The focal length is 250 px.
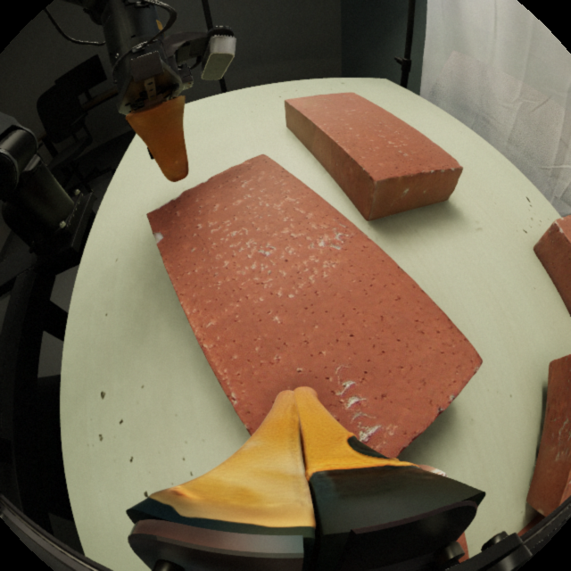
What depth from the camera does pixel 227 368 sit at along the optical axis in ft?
0.39

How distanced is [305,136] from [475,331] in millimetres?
294

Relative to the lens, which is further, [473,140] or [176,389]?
[473,140]

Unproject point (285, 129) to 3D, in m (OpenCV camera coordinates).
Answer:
(0.001, -0.243, 0.344)

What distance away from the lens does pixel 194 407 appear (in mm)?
155

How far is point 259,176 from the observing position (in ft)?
0.64

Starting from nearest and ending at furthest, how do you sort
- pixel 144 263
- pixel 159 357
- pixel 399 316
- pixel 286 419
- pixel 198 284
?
pixel 286 419
pixel 399 316
pixel 198 284
pixel 159 357
pixel 144 263

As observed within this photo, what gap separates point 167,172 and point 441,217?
0.904 ft

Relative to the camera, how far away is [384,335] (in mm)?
120

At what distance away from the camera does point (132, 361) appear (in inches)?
6.87

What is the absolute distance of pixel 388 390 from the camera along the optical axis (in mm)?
106

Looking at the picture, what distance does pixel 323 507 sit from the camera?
25 millimetres

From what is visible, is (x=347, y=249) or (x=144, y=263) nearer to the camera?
(x=347, y=249)

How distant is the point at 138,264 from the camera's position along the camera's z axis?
227 millimetres

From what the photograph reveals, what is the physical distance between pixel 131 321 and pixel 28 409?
0.21 m

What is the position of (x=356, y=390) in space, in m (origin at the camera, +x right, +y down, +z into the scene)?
(0.033, 0.049, 0.108)

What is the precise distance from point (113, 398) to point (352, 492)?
0.21 metres
